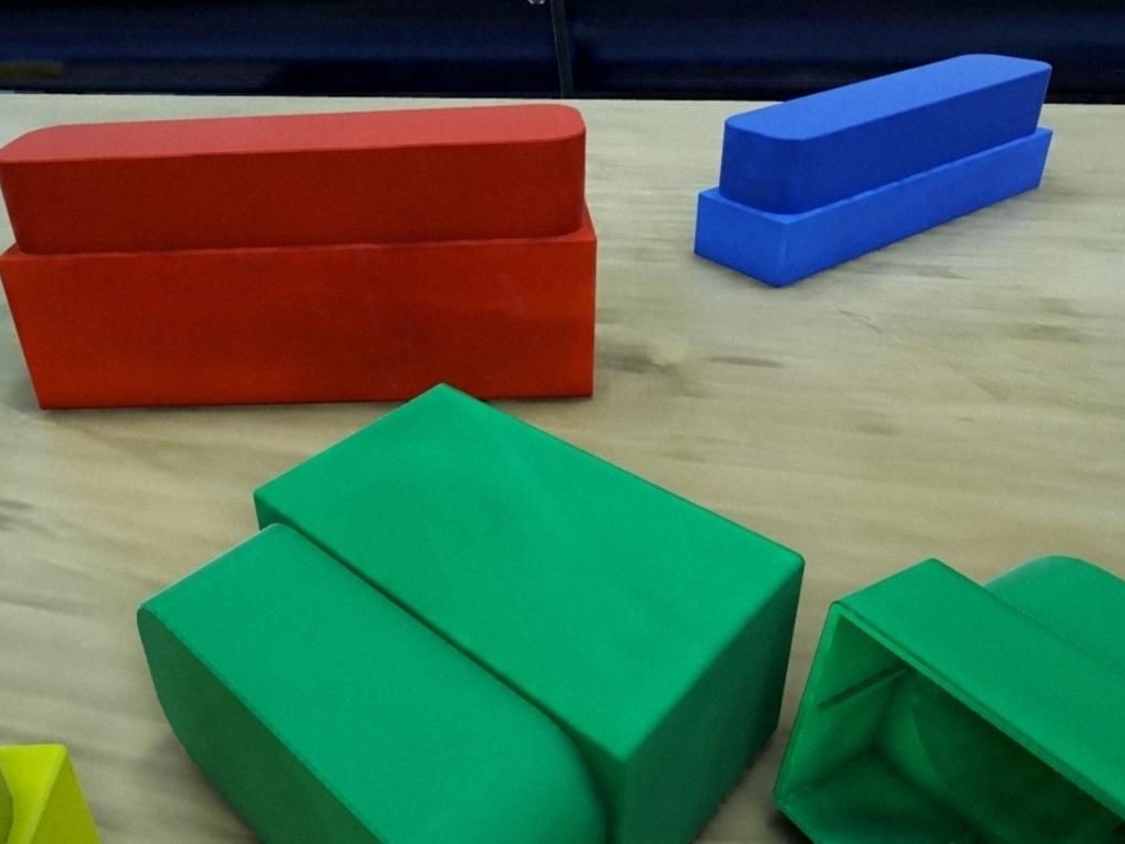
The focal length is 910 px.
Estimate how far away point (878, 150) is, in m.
0.247
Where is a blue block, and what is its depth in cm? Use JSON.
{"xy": [780, 192], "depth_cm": 23.8}
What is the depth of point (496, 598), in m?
0.107
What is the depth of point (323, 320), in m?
0.195
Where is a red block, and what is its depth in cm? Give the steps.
Pixel: (432, 263)
Endpoints: (291, 115), (302, 403)
Apparent size = √((302 − 291)² + (403 − 115)²) = 288 px
Real size ≈ 6.4 cm
Distance from the camera = focal length × real size / apparent size = 910 × 6.4 / 288 = 20.2 cm
